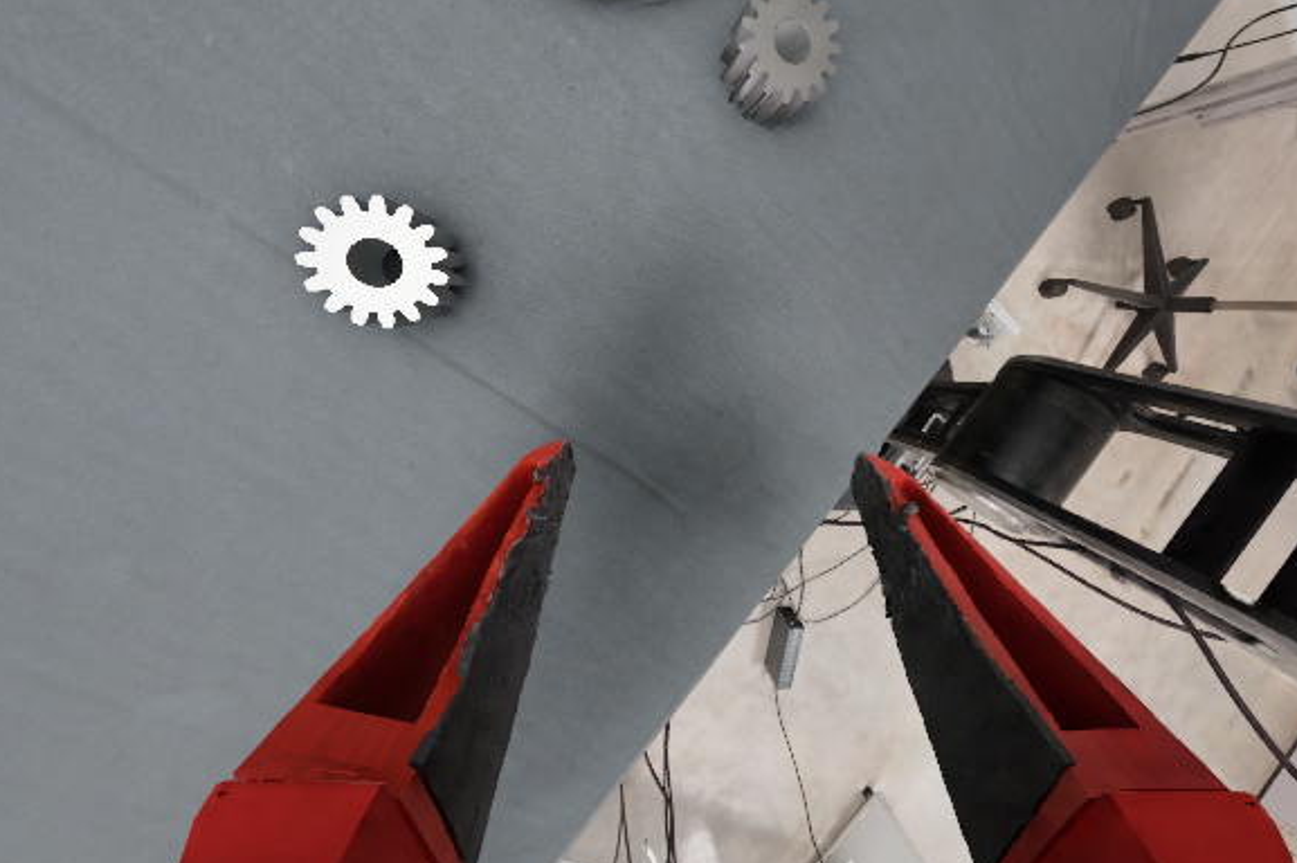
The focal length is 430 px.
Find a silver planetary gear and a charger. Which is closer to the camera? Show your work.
Silver planetary gear: pixel (774, 66), depth ~ 16.2 cm
Charger: pixel (792, 632), depth ~ 125.9 cm
Depths: 16.2 < 125.9
Closer to the camera: silver planetary gear
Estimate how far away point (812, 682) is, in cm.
143.7
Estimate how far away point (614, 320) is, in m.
0.186
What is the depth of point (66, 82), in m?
0.130
